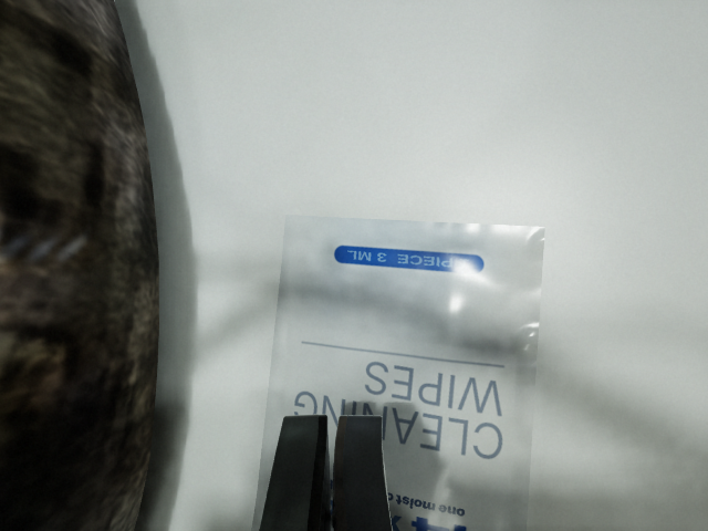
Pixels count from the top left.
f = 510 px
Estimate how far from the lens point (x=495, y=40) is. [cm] Estimated at 10.6 cm.
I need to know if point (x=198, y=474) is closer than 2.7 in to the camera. No.
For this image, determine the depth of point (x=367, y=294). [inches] 4.3 in.
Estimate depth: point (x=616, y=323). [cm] 9.7 cm or so.
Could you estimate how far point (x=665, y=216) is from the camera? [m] 0.095 m, roughly.
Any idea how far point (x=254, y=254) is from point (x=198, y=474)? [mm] Somewhere around 55 mm.
